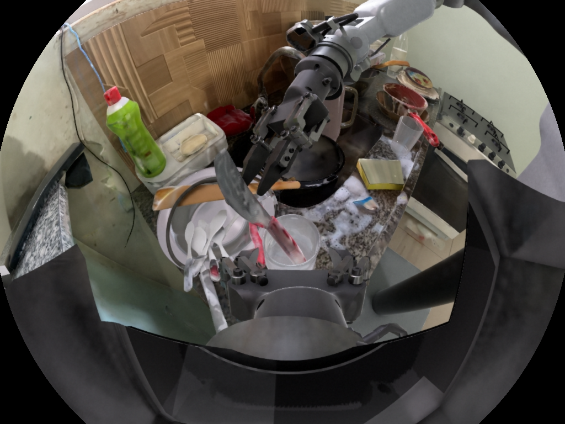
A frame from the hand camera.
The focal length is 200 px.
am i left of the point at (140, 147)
no
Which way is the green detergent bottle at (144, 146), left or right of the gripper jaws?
left
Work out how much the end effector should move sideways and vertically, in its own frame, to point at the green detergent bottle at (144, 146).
0.281 m left / 0.162 m up
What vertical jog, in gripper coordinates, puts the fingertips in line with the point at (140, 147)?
0.160 m up
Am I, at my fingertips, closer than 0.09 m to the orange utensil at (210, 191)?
no
